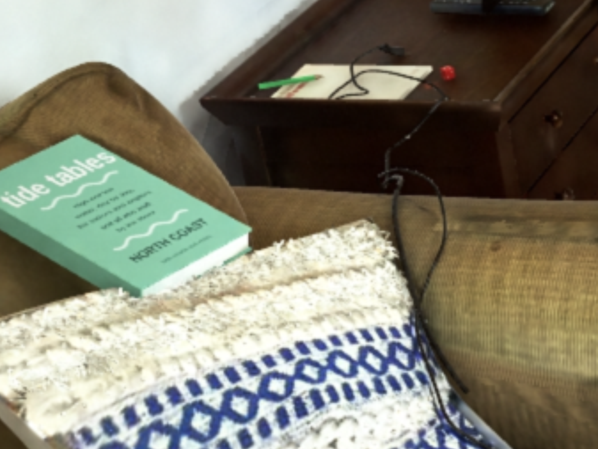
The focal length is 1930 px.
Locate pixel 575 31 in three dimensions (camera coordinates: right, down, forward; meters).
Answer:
(0.356, -0.249, 2.486)

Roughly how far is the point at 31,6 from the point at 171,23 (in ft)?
0.950

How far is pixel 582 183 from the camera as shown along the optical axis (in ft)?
8.526

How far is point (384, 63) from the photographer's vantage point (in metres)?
2.567

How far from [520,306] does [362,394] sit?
0.603ft

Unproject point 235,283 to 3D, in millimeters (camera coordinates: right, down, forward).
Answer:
(-60, 55, 1833)

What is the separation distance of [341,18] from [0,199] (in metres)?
0.982

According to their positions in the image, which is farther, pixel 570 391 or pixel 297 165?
pixel 297 165

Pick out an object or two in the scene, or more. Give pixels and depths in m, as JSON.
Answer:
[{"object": "black remote control", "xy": [515, 6], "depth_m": 2.591}, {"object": "green book", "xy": [54, 208], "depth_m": 1.868}, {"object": "black cable", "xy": [384, 47], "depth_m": 2.556}]

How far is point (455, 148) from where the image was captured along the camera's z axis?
2390mm

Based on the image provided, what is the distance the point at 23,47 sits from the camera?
2.282 m

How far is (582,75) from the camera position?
257.9 cm

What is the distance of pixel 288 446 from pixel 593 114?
1.022m

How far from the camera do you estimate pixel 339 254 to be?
75.45 inches

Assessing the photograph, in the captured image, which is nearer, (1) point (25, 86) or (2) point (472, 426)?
(2) point (472, 426)

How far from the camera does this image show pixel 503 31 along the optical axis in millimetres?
2581

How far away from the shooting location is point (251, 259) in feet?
6.165

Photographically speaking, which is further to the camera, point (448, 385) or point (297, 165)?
point (297, 165)
